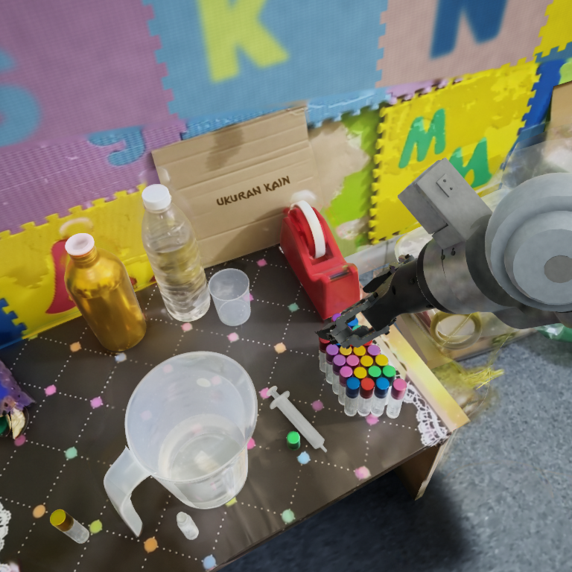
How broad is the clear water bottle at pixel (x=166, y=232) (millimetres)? Around 65 millimetres, I'd say.
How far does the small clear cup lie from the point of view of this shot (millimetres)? Maybe 766 millimetres.
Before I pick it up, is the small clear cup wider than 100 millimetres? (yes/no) no
